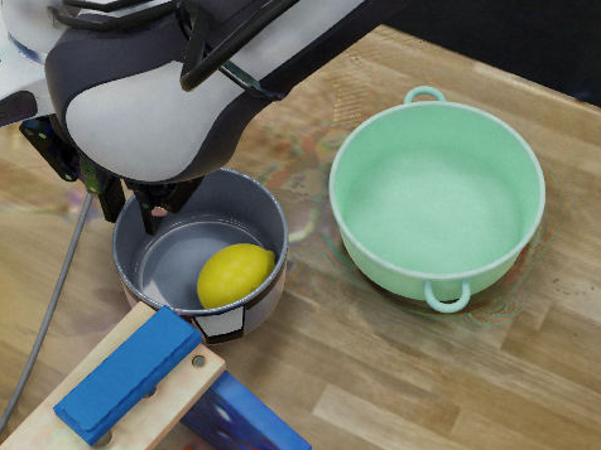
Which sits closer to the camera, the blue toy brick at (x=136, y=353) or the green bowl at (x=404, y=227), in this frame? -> the blue toy brick
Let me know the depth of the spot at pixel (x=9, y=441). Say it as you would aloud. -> seventy-eight centimetres
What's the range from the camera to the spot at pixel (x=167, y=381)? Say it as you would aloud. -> eighty centimetres
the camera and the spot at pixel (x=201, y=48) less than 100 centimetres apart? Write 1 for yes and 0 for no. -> 1
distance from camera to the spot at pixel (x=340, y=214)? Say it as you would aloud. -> ninety-four centimetres
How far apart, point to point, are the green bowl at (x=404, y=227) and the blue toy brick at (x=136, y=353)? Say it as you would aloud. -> twenty-eight centimetres
